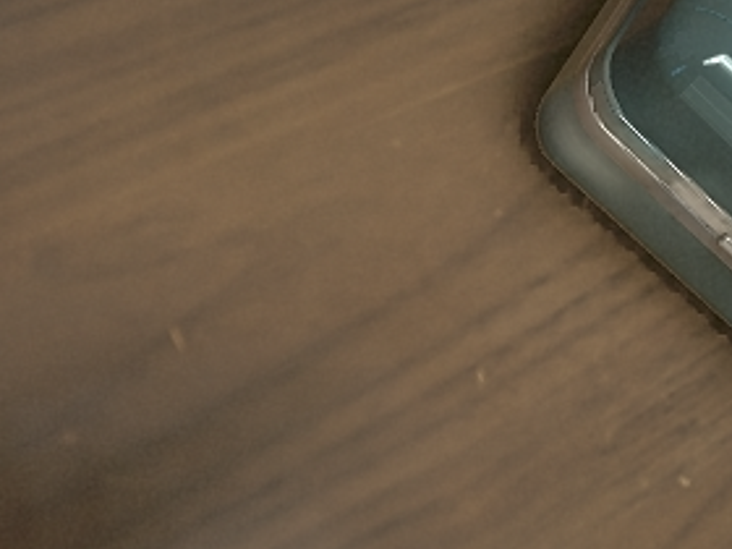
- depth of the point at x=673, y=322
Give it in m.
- About 0.21 metres
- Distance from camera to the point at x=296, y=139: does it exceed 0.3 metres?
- Nope
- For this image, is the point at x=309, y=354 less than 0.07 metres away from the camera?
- Nope
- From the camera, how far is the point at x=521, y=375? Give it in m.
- About 0.19 metres
